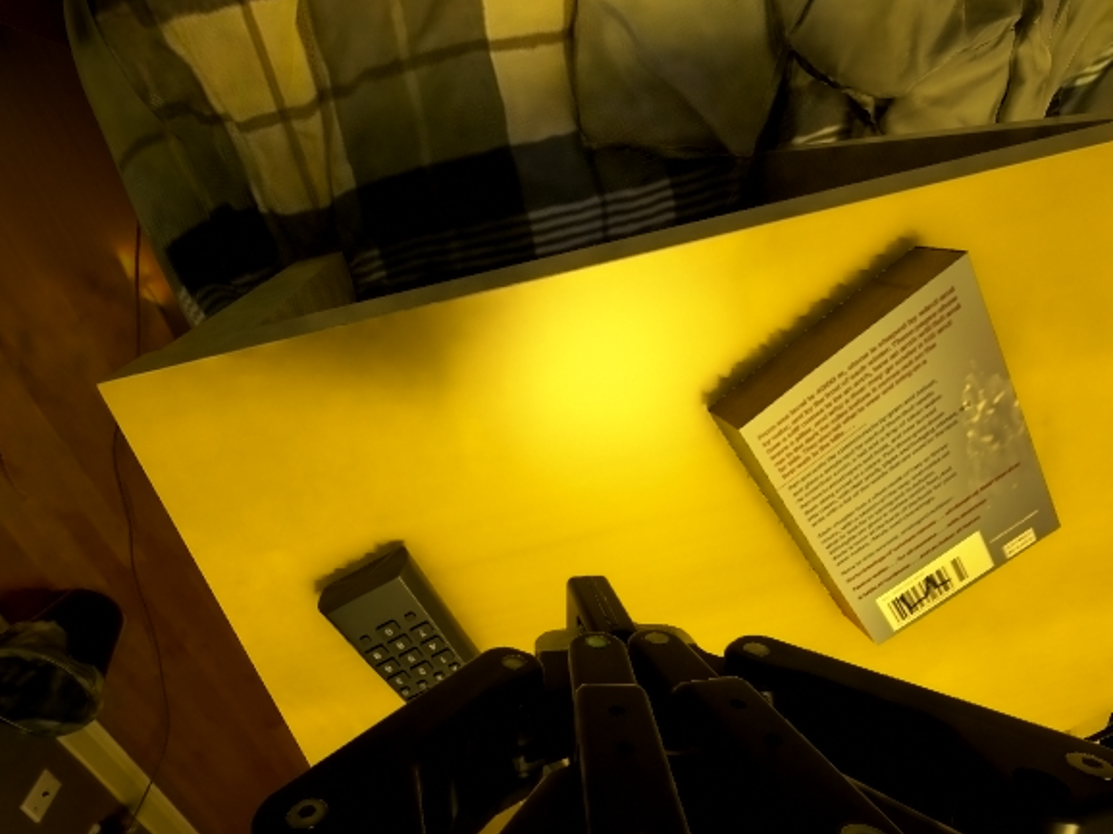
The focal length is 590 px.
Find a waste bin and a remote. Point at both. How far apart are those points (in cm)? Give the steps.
Waste bin: pixel (18, 671), depth: about 138.2 cm
Remote: pixel (397, 603), depth: about 28.1 cm
Gap in the image plane: about 112.2 cm
Depth gap = 138.2 - 28.1 = 110.1 cm
Total distance = sqrt(gap in the image plane^2 + depth gap^2) = sqrt(112.2^2 + 110.1^2) = 157.2 cm
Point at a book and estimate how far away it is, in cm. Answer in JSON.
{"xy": [821, 434], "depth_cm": 25.8}
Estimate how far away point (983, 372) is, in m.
0.255
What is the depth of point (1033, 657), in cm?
39.1
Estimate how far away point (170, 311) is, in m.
1.220
